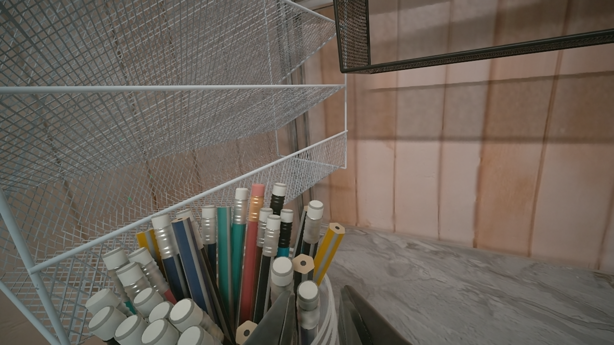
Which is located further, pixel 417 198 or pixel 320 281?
pixel 417 198

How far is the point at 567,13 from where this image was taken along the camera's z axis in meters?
0.30

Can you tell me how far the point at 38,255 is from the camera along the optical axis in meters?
0.21

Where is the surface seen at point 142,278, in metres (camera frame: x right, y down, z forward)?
(-0.062, 0.040, 0.098)

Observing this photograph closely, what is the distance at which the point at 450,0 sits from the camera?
1.119ft

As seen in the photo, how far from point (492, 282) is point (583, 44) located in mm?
268

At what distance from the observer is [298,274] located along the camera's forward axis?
0.279ft

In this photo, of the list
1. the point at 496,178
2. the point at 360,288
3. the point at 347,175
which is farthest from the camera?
the point at 347,175

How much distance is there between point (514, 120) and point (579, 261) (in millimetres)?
206

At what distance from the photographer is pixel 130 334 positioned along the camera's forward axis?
2.70 inches

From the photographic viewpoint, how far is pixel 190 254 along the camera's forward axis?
113mm

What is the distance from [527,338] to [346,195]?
306 mm

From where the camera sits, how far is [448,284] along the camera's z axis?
0.31 meters

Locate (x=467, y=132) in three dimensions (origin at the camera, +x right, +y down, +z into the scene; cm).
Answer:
(23.3, -5.8, 37.4)

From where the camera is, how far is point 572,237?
13.51 inches

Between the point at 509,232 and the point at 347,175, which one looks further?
the point at 347,175

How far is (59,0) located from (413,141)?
40.9 cm
